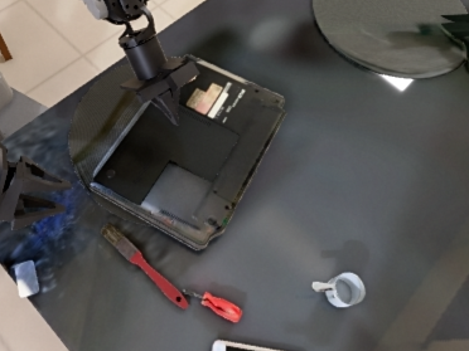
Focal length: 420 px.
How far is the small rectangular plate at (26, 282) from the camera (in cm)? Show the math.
Actual size ≈ 5.3 cm
Opposite edges: (23, 262), (29, 295)
Size in the image = √((29 - 23)² + (295 - 262)²) = 34 px
Depth = focal length × actual size / size in the image = 420 × 5.3 / 34 = 65.5 cm
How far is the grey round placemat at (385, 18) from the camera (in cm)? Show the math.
Actual size ≈ 31.7 cm
Opposite edges: (315, 18), (444, 18)
Size in the image = 444 - 315 = 129 px
Depth = focal length × actual size / size in the image = 420 × 31.7 / 129 = 103.2 cm
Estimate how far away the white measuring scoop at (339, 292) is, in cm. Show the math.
Actual size ≈ 4.7 cm
Opposite edges: (335, 277), (344, 306)
Size in the image = √((344 - 335)² + (306 - 277)²) = 30 px
Depth = focal length × actual size / size in the image = 420 × 4.7 / 30 = 65.8 cm
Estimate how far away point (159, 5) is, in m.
1.987
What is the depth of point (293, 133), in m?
0.826
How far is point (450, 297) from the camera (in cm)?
70.4
